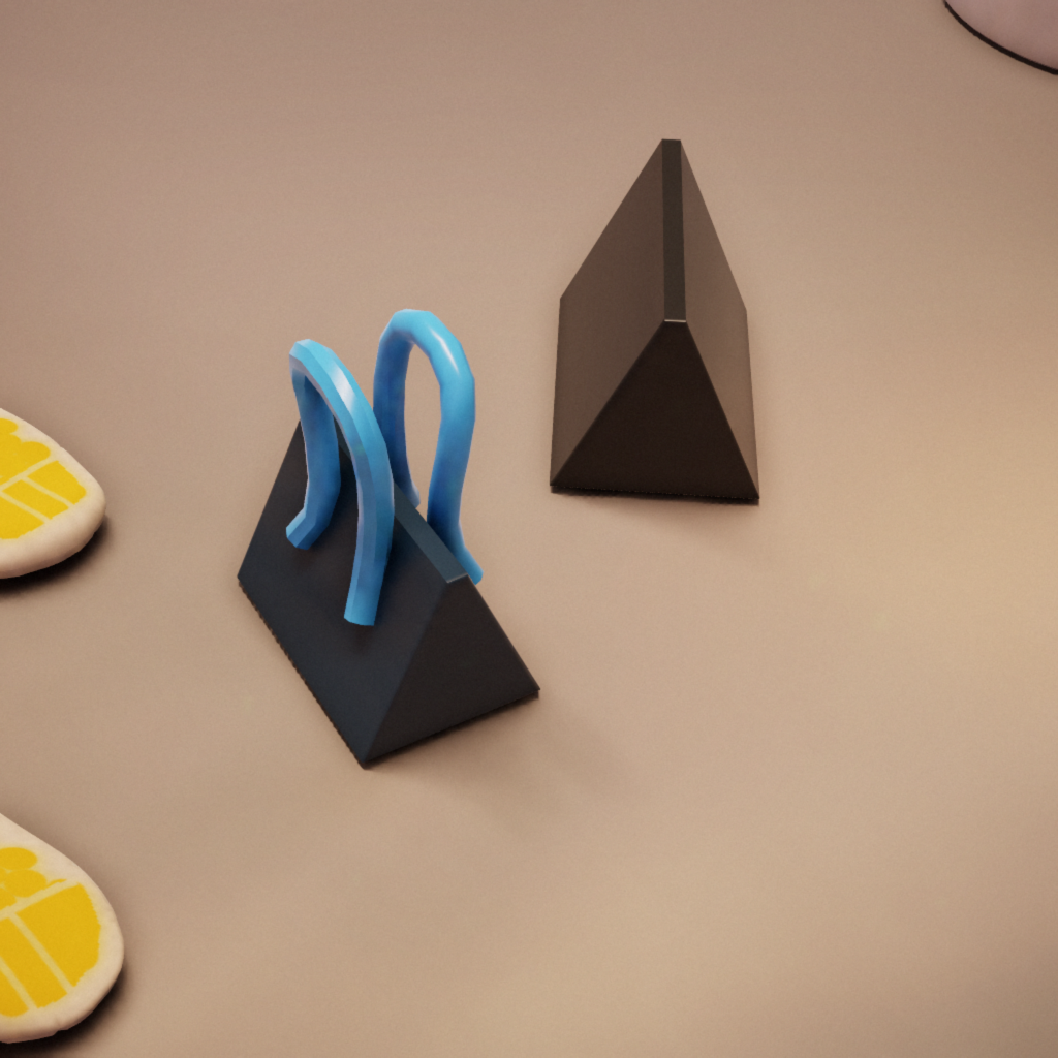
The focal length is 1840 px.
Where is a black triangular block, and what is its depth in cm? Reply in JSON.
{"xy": [652, 373], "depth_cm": 26.3}
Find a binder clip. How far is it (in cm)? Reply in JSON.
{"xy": [349, 488], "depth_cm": 24.0}
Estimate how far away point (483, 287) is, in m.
0.319
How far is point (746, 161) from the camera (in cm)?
35.4
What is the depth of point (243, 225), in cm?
33.0
